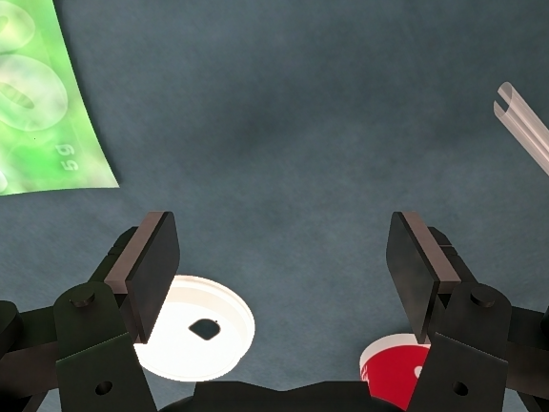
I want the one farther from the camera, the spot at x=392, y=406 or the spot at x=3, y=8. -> spot at x=3, y=8
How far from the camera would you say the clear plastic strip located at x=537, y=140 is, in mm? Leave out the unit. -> 153
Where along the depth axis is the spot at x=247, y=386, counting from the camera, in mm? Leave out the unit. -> 67
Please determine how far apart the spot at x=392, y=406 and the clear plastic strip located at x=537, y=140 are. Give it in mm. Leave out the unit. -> 141
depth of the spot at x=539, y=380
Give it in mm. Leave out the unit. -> 79
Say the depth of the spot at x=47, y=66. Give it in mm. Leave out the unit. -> 152
